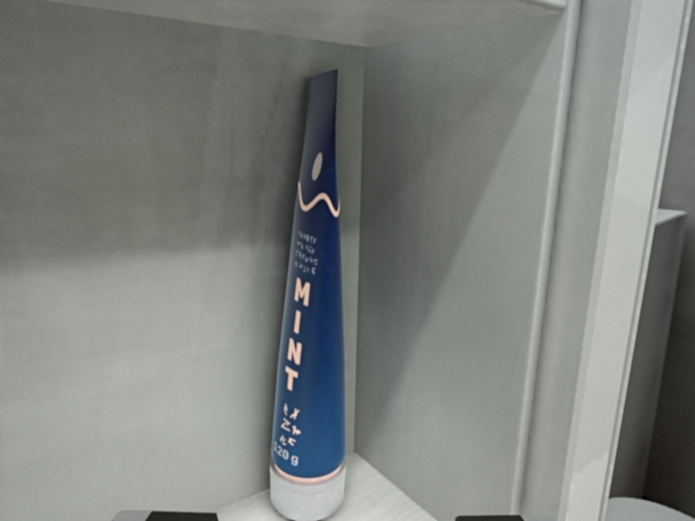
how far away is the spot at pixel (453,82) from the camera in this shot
18.8 cm

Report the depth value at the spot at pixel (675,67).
16.2 cm

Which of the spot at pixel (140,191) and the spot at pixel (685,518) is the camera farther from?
The spot at pixel (685,518)

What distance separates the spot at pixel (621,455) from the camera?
21.8 cm

